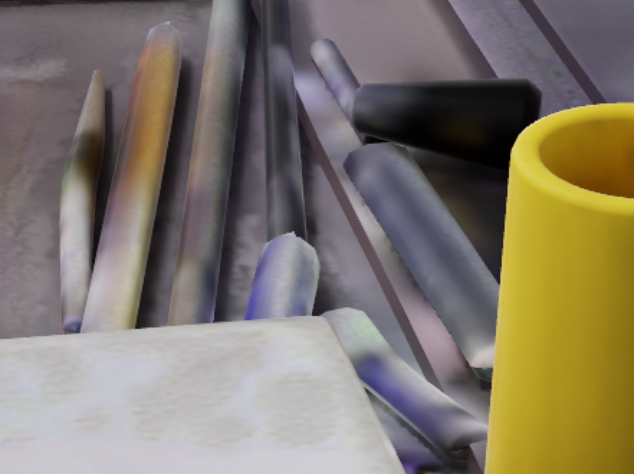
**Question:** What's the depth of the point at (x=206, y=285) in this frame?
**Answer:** approximately 0.693 m

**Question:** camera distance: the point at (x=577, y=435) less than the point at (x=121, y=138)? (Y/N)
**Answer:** Y

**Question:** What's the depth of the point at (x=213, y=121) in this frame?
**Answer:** approximately 0.744 m

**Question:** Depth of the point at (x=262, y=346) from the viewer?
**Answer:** approximately 0.652 m

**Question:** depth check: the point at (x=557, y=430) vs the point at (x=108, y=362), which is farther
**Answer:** the point at (x=108, y=362)

